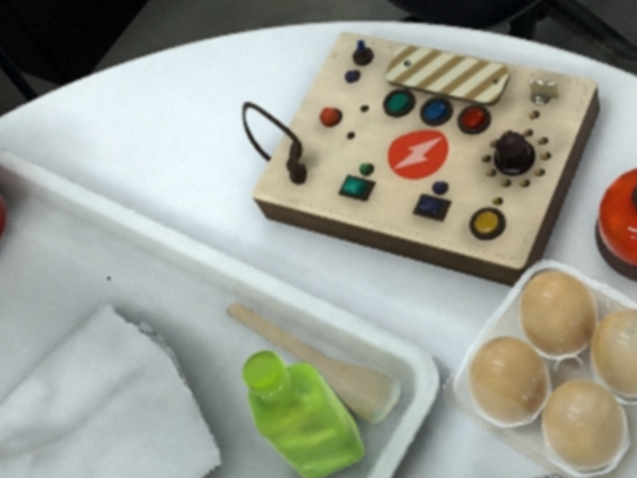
Would you say the surface at (142, 6) lies more than 300 centimeters from where the camera is? Answer yes or no.
no
Depth estimate for the wooden switch board seen at (472, 136), please. Report lengths in centimeters. Leave out the unit.
67.8
The surface at (67, 415): less than 29 centimeters from camera? Answer yes or no.
no
